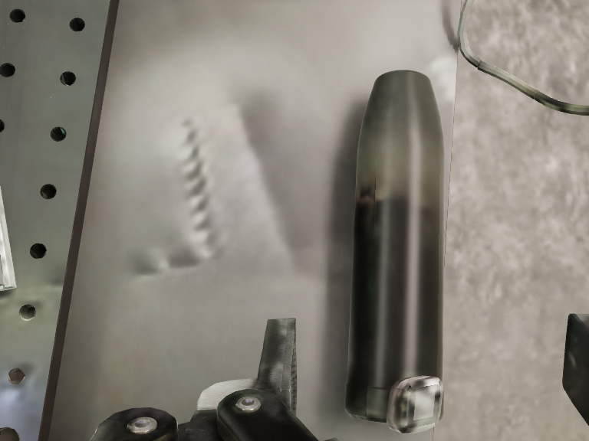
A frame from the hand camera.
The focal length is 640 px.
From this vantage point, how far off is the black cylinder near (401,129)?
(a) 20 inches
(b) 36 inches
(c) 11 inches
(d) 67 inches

c

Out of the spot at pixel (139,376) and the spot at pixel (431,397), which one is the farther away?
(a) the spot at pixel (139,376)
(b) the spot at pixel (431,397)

a

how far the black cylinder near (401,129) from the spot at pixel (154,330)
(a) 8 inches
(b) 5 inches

b

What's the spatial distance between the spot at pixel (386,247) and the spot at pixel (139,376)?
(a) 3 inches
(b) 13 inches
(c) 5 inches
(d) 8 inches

c

